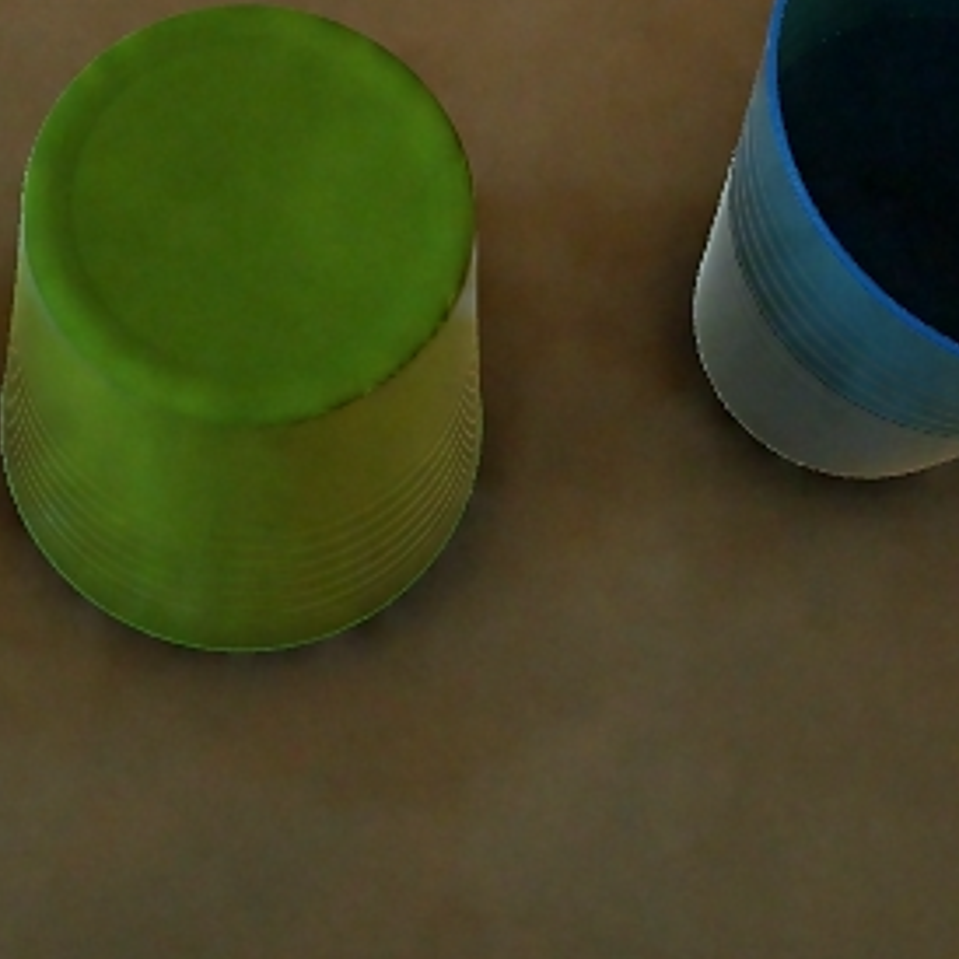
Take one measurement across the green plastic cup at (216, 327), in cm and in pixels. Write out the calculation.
Real size ≈ 5.8 cm
Endpoints: (10, 327), (476, 327)
Size in pixels = 476 - 10 = 466 px
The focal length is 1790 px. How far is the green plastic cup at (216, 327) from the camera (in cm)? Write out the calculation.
Distance from the camera = focal length × real size / size in pixels = 1790 × 5.8 / 466 = 22.3 cm
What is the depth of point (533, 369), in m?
0.291
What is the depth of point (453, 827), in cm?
26.9
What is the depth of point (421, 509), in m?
0.252
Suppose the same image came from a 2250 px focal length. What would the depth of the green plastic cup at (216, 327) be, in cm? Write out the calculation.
Distance from the camera = focal length × real size / size in pixels = 2250 × 5.8 / 466 = 28.0 cm
